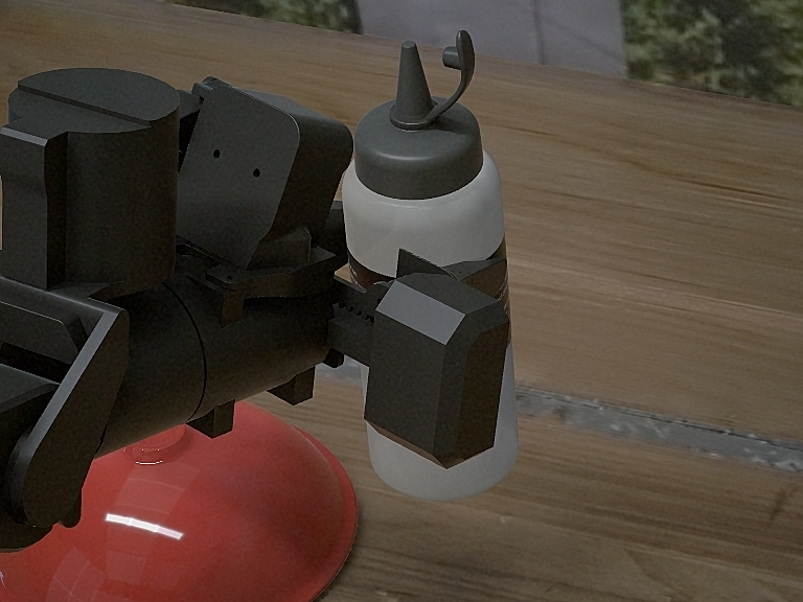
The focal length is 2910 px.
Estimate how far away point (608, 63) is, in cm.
153.9
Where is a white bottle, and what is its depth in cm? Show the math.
Position in the image: (400, 178)
Opposite edges: (345, 174), (481, 145)
Size in pixels = sqrt((481 - 345)**2 + (174 - 145)**2) = 139 px
True size ~ 5.5 cm
Distance = focal length * true size / size in pixels = 2910 * 5.5 / 139 = 115.1 cm
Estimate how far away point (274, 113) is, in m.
1.012
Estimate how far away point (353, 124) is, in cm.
151.6
